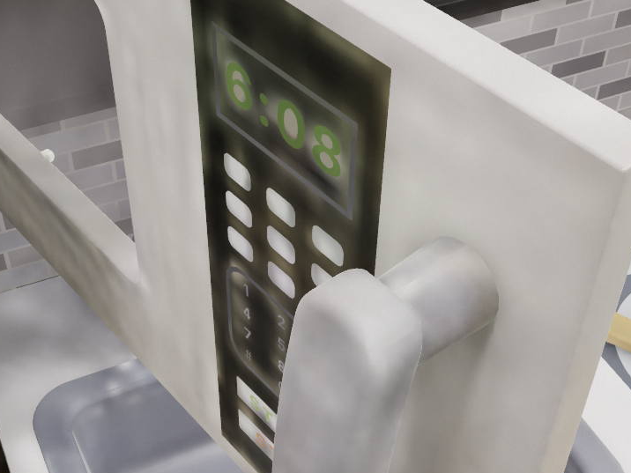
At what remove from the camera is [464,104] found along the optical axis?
0.437 feet

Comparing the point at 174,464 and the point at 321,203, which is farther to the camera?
the point at 174,464

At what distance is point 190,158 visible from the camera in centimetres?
20.3

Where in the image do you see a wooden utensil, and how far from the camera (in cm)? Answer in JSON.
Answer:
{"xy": [629, 333], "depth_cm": 56.7}

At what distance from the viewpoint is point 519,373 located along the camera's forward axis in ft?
0.490

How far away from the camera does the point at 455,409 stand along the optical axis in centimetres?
16.8

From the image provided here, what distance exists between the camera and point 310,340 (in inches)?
5.50

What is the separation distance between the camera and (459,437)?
0.170 metres

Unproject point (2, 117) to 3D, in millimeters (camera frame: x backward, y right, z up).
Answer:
(-310, -93, 35)

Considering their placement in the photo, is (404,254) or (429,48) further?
(404,254)

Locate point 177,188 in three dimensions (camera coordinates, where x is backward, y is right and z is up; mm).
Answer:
(-214, -28, 10)

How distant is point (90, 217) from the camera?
10.97 inches

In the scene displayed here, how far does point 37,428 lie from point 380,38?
1.396 ft

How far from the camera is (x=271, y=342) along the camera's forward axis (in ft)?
0.693

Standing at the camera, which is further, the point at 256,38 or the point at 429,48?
the point at 256,38

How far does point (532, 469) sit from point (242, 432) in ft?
0.338

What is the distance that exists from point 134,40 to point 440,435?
94 mm

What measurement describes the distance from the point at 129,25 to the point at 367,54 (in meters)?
0.070
